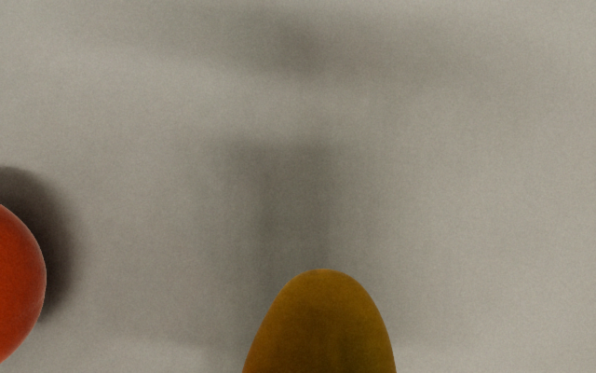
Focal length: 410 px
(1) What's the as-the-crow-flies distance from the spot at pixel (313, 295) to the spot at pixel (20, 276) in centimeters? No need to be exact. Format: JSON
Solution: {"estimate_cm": 12}
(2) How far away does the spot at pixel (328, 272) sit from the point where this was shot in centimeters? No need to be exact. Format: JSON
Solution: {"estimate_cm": 11}
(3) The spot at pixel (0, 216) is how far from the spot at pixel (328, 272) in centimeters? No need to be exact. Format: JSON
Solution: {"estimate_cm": 13}
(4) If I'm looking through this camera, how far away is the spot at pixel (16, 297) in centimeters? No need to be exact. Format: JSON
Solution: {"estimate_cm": 16}
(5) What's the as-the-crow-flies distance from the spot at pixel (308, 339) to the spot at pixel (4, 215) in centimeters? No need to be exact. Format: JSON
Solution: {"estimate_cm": 14}
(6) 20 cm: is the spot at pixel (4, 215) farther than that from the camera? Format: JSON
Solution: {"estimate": false}
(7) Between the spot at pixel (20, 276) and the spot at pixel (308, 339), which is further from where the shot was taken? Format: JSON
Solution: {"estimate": "spot at pixel (20, 276)"}
